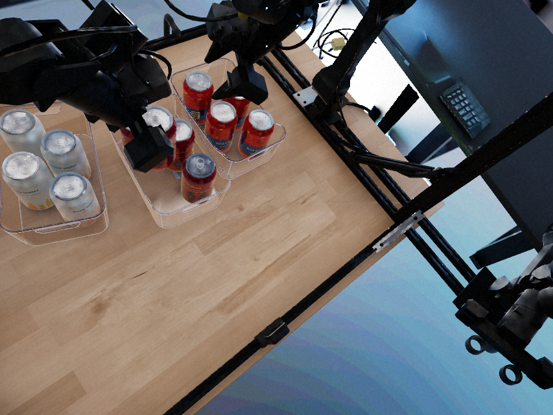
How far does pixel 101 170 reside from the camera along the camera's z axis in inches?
32.09

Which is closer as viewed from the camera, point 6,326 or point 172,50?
point 6,326

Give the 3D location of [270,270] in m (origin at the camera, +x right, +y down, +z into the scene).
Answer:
(-0.013, 0.134, 0.816)

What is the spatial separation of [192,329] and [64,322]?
221 mm

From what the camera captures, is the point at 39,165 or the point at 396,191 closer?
the point at 39,165

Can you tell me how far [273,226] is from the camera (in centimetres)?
85.9

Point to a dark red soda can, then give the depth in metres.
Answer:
(195,177), 0.728 metres

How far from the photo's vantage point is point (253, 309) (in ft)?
2.54

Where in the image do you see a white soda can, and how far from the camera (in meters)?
(59,154), 0.675 meters

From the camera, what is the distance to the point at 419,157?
6.465 ft

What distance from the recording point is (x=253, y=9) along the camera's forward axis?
0.50 metres

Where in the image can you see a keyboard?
(463,115)

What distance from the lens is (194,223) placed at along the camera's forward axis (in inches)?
32.17

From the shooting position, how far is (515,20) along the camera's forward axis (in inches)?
56.65

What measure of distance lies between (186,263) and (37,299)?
0.858 ft

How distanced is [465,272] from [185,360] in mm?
677

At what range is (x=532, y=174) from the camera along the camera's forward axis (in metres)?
1.10

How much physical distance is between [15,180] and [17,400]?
354 millimetres

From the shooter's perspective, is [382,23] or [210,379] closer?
[210,379]

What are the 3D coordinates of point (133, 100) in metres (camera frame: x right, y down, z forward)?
(-0.194, -0.146, 0.524)
